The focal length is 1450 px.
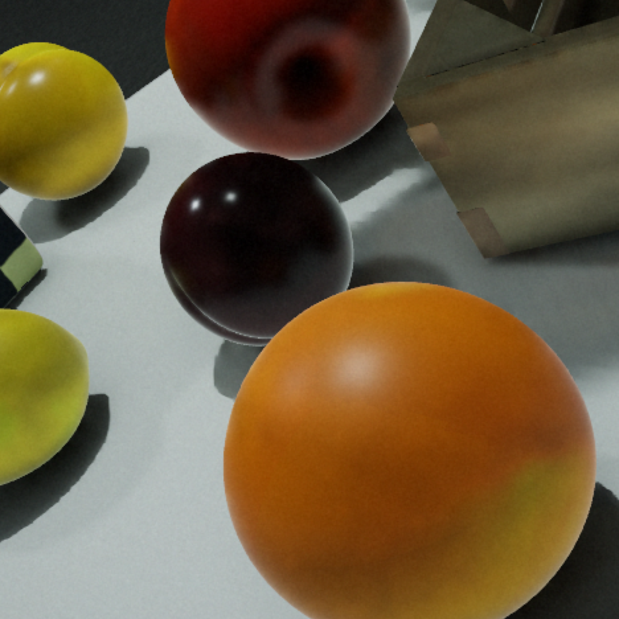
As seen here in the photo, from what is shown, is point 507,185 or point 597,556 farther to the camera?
point 507,185

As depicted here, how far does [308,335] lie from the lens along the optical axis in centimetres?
26.9

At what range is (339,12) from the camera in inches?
16.90

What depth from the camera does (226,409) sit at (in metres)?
0.395

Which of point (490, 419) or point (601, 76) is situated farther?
point (601, 76)

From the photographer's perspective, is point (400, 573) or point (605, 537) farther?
point (605, 537)

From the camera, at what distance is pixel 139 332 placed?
0.453m

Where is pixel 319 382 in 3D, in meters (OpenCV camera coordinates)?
(0.002, 0.013, 0.259)

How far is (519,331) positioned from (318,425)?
4.4 centimetres

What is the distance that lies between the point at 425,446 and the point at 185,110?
34.0cm

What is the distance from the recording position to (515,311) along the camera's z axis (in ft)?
1.185

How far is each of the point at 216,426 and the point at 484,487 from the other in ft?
0.492

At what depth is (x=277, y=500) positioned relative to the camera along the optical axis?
0.259 m

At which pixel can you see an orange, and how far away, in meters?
(429,410), 0.253 meters

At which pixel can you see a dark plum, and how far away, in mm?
(247,246), 371 mm

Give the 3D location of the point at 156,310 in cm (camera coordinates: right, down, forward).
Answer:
(-4.8, 0.0, 45.8)

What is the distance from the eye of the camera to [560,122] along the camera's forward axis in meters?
0.346

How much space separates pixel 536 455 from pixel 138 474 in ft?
0.533

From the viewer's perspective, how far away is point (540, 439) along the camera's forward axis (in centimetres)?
25.8
